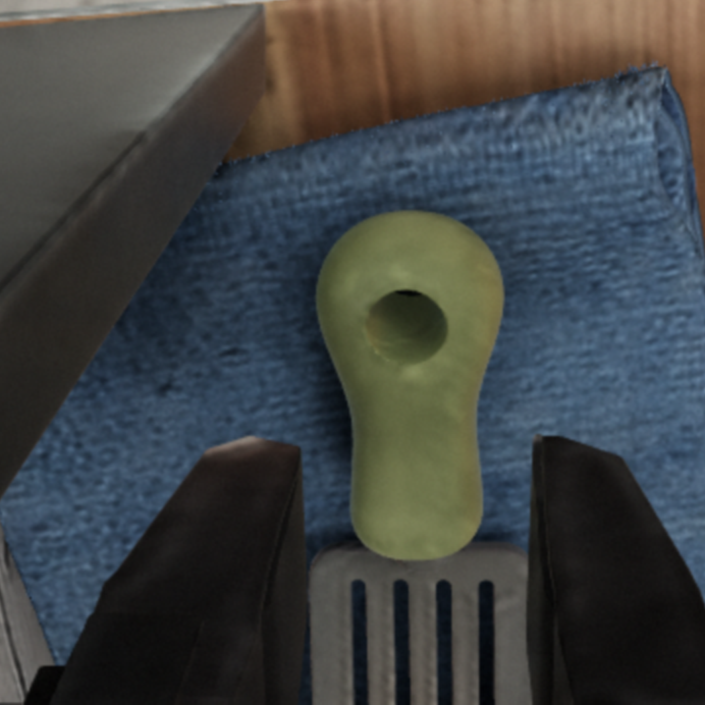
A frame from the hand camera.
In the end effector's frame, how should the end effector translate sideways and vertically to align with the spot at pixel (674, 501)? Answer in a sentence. It's 3.6 cm right and 1.4 cm down in the gripper's frame.
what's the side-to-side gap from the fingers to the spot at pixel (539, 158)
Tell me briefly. 1.5 cm right, more or less.
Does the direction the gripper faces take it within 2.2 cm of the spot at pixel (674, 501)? no
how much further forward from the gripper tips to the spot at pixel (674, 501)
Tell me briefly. Close to 2.5 cm.
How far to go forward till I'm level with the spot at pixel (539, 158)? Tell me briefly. Around 2.1 cm to go.
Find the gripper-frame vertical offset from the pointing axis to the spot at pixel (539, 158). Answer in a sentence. Jog 3.9 cm up.
